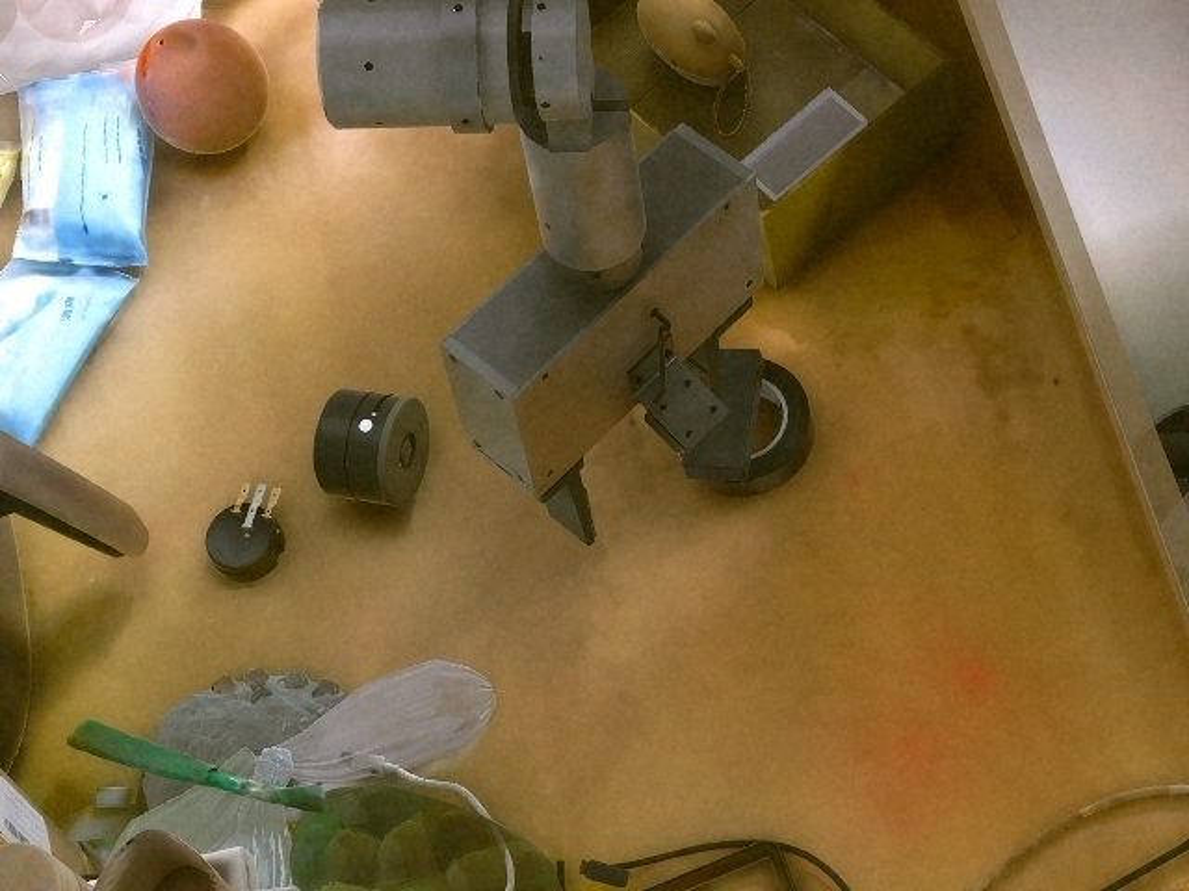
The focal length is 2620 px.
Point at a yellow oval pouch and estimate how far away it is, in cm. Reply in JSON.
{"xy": [708, 41], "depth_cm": 135.6}
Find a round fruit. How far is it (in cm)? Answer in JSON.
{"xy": [210, 62], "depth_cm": 141.2}
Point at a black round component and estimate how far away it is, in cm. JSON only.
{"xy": [238, 544], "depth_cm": 132.9}
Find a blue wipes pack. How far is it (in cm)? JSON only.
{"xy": [106, 134], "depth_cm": 144.3}
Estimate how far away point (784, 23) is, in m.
1.41
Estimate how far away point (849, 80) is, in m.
1.38
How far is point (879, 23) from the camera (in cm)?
133.1
